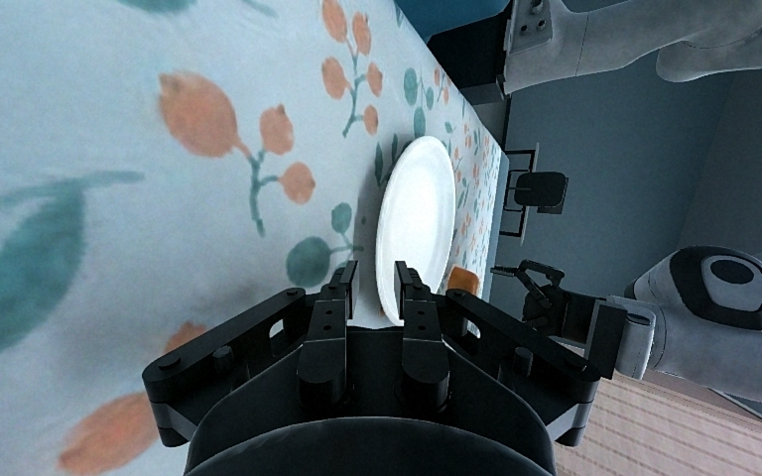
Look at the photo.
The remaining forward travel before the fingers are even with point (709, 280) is 4.7 in.
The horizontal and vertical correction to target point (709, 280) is 15.9 in right and 2.3 in down.
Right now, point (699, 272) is 16.7 in from the gripper tips.
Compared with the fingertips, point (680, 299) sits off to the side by 15.2 in right.
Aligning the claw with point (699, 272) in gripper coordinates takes 15.7 in right and 2.1 in down.
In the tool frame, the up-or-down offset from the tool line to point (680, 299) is 3.5 in down.
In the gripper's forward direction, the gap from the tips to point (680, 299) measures 5.0 in.
